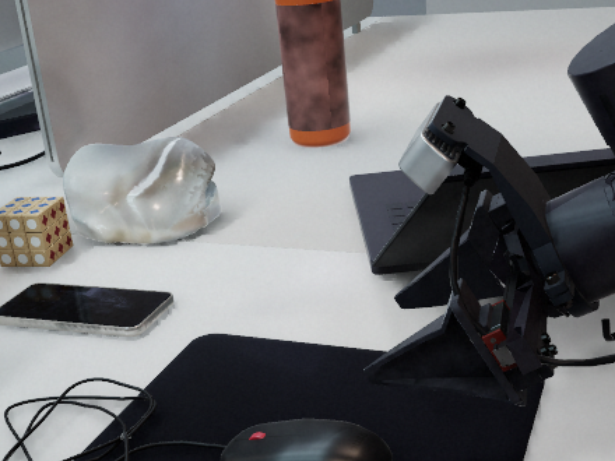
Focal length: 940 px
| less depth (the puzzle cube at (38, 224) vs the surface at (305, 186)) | The puzzle cube at (38, 224). |
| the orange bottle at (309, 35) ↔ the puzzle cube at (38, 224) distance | 0.461 meters. |
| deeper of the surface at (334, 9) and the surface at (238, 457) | The surface at (334, 9). |
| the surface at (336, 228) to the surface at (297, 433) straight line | 0.435 meters. |
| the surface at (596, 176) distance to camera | 0.685 meters. |
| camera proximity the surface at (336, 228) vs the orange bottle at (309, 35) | The surface at (336, 228). |
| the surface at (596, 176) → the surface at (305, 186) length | 0.503 meters. |
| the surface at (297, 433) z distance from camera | 0.587 meters. |
